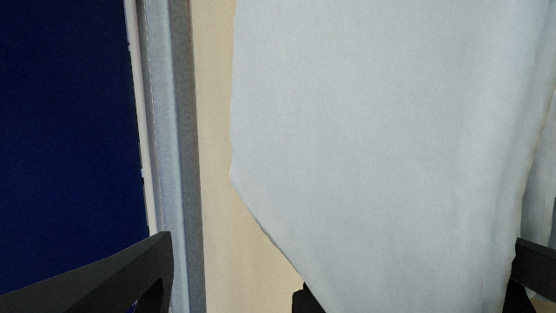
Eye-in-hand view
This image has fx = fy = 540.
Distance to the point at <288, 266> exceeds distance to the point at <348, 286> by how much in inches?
12.9 in
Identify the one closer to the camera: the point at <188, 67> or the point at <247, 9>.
the point at <247, 9>
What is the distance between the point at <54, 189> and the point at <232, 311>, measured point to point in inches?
13.3 in
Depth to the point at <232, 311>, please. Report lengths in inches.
31.0 in
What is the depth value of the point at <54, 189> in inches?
33.3 in
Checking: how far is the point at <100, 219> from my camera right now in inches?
35.5 in
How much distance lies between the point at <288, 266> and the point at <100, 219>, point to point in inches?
19.9 in
